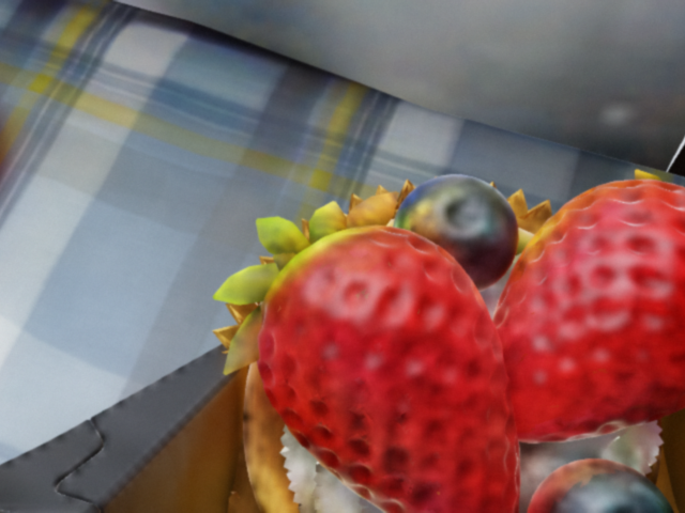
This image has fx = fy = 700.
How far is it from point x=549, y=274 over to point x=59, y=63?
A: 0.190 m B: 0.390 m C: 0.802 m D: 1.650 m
A
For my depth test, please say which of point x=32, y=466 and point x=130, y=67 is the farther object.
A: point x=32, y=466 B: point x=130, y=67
B
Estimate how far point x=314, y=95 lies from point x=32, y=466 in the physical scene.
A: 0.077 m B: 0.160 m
B
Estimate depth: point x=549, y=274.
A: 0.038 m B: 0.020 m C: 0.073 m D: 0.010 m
C
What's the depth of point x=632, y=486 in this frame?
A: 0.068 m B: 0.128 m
A
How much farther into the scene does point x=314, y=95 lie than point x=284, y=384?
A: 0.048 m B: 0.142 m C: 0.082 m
B
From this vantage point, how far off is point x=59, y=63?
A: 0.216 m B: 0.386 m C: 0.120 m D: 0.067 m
A
